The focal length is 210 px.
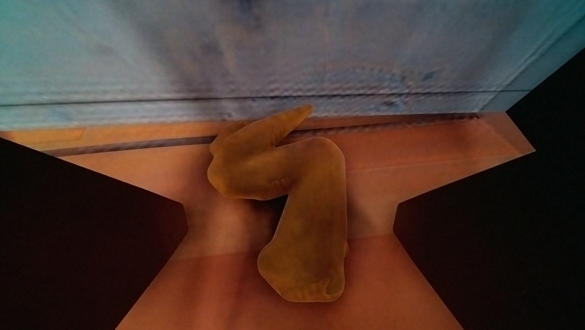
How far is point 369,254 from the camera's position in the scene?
79 millimetres

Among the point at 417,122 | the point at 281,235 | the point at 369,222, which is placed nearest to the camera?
the point at 281,235

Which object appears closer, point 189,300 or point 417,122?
point 189,300

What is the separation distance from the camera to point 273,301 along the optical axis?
72 mm

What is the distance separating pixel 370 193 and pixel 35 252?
93mm

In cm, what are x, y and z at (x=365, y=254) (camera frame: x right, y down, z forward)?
(2.7, 3.3, 7.9)

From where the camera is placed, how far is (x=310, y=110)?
0.09m

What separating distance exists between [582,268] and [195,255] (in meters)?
0.09

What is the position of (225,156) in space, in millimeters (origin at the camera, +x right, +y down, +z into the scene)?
(-24, -3, 76)

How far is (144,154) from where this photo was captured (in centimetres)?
10.0

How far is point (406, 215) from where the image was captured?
0.222 feet

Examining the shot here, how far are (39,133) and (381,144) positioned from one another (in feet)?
0.55

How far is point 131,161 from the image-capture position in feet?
0.32

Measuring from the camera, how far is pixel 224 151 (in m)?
0.08

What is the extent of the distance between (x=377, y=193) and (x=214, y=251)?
2.73 inches

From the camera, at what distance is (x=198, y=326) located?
6.9 centimetres

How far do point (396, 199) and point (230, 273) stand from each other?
0.07 m

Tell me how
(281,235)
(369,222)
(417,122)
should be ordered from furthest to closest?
(417,122) → (369,222) → (281,235)

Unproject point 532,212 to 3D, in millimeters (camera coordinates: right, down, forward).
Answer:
(38, 7, 33)

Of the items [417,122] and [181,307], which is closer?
[181,307]

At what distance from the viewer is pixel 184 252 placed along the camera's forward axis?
79mm

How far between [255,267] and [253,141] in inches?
1.79
